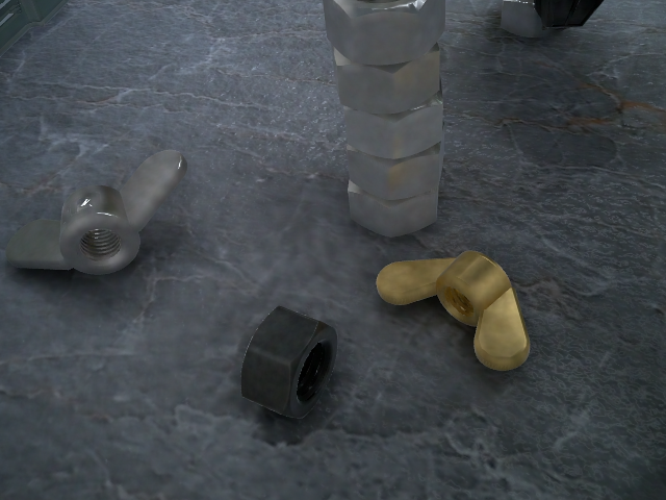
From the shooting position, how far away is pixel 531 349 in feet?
0.53

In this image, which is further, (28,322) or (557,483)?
(28,322)

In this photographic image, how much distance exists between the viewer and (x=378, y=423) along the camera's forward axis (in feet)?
0.50

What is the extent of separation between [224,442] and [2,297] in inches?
3.17

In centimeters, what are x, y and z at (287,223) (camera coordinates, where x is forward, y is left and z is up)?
(19.9, 1.3, 0.7)

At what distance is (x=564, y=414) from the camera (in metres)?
0.15

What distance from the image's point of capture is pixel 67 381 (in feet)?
0.55

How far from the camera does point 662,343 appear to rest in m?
0.16

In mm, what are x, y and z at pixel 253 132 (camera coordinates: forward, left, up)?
(231, 26, 38)

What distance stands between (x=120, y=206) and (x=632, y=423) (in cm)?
13.4

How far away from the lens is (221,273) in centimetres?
18.7

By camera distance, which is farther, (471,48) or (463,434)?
(471,48)

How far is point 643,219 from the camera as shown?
186 millimetres

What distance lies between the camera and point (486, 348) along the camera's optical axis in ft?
0.49

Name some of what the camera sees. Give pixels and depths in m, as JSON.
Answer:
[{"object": "silver wing nut", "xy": [98, 226], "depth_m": 0.180}, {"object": "brass wing nut", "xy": [461, 288], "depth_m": 0.158}, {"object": "black nut", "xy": [293, 339], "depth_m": 0.144}]

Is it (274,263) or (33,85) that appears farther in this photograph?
(33,85)

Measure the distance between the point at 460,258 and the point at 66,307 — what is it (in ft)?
0.34
